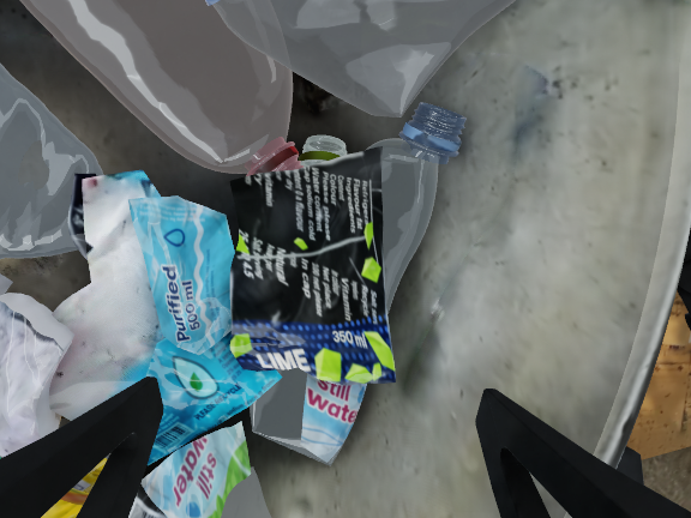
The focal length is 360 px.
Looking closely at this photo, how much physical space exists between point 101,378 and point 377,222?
166 mm

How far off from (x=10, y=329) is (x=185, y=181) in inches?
4.54

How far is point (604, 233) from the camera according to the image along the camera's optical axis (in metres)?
0.15

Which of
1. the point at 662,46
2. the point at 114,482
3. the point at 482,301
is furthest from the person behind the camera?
the point at 482,301

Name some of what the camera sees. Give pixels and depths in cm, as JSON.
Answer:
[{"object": "crumpled whitish scrap", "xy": [22, 333], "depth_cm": 15.7}, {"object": "bottle", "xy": [421, 143], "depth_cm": 18.4}]

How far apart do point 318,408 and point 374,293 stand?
0.231ft

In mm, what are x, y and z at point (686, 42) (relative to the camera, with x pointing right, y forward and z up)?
(110, 130, 71)

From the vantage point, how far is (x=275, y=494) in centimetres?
20.4

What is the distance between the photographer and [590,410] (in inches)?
5.60

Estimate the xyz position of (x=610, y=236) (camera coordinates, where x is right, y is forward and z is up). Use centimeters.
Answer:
(10.1, 15.0, 0.9)

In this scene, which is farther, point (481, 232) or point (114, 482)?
point (481, 232)

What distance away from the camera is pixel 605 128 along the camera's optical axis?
150 mm

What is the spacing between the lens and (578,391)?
147 millimetres

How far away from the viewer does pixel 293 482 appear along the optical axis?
0.672ft

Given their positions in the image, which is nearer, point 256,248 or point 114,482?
point 114,482

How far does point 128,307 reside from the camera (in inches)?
6.99

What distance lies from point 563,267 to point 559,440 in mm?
103

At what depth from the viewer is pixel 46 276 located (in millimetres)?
201
